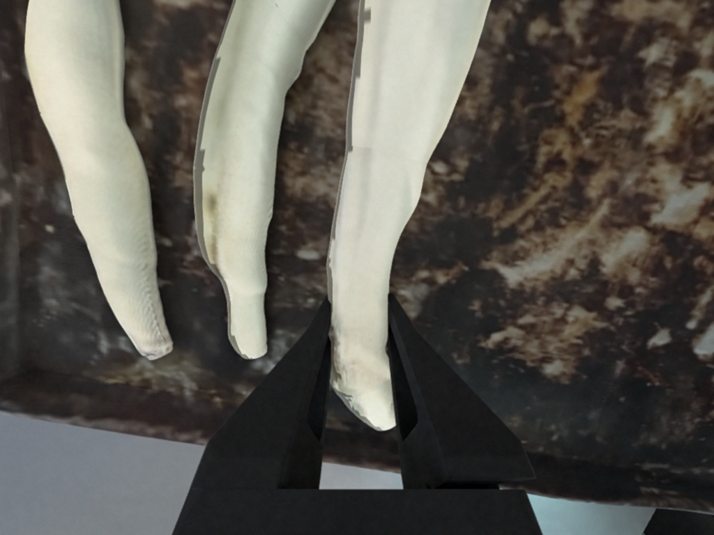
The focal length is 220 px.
Along the viewing direction, how far away is the white dough rope @ (73,32)? Reply in plain English.
Answer: The camera is 4.2 inches from the white dough rope @ (73,32).
So how far away from us is pixel (510,191) in this picture? Reply in plain English.
Answer: Estimated at 6.0 inches.
how far apart pixel (85,345) and the white dough rope @ (73,32)
Reply in plain English.
Answer: approx 7.5 inches
Guess how far pixel (488,234) is from the lens. Reply in plain English.
Answer: I'd say 6.2 inches.
Pixel (639,170) and pixel (577,438): which of them is farther from the lens? Reply in plain English.
Answer: It would be pixel (577,438).
What's the straight distance from pixel (510,191) over to pixel (654,183)? Reply in plain English.
Answer: My estimate is 3.8 inches.
For pixel (85,345) and pixel (565,18), which is farther from the camera? Reply in plain English.
Answer: The farther one is pixel (85,345).
